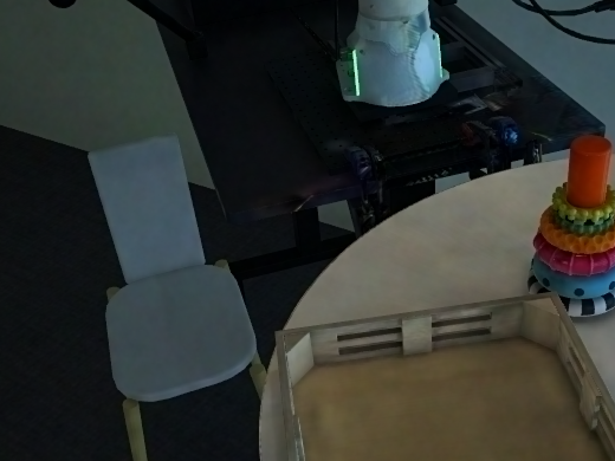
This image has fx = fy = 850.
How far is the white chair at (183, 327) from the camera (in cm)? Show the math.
True size ≈ 32.7 cm
Endpoints: (108, 344), (248, 313)
Apparent size = √((248 − 108)² + (344 − 313)²) = 143 px
Depth = focal length × true size / apparent size = 850 × 32.7 / 143 = 194.4 cm
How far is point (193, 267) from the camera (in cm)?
213.6
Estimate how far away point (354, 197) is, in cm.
130.6
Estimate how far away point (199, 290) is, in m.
2.060
